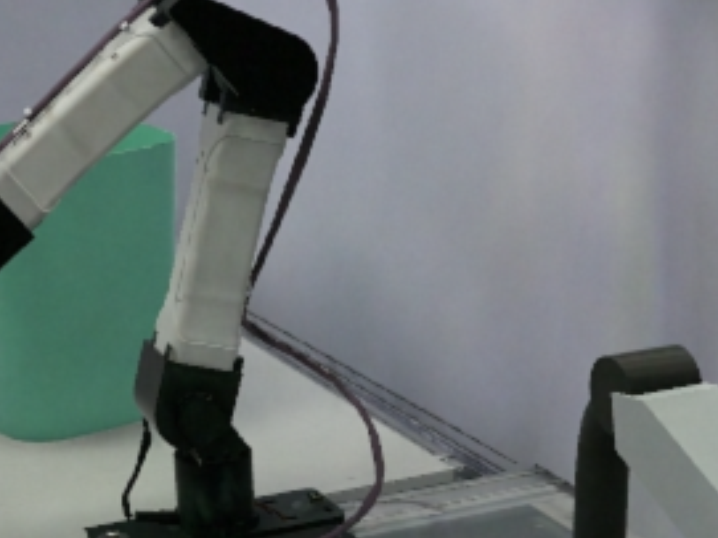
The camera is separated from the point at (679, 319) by 5.2 feet.
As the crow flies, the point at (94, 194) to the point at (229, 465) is 1.2 feet.
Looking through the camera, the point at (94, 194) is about 6.1 feet away.
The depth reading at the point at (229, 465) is 5.2 feet.
